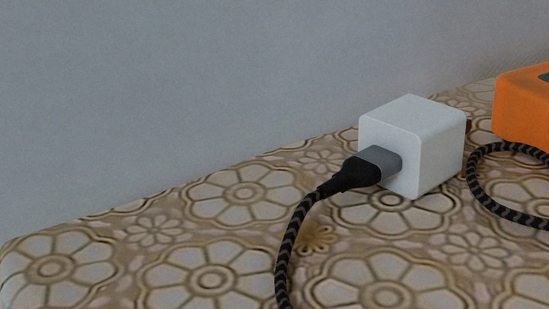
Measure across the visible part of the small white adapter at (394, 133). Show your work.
Physical size ≈ 3.6 cm
Endpoints: (394, 99), (394, 192)
Size in the image = 192 − 99 = 93 px
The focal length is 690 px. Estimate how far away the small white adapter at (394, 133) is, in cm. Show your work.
Distance = focal length × physical size ÷ size in the image = 690 × 3.6 ÷ 93 = 26.7 cm
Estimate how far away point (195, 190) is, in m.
0.276
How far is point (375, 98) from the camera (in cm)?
35.1
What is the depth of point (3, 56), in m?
0.249
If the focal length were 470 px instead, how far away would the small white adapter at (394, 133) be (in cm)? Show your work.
Distance = focal length × physical size ÷ size in the image = 470 × 3.6 ÷ 93 = 18.2 cm
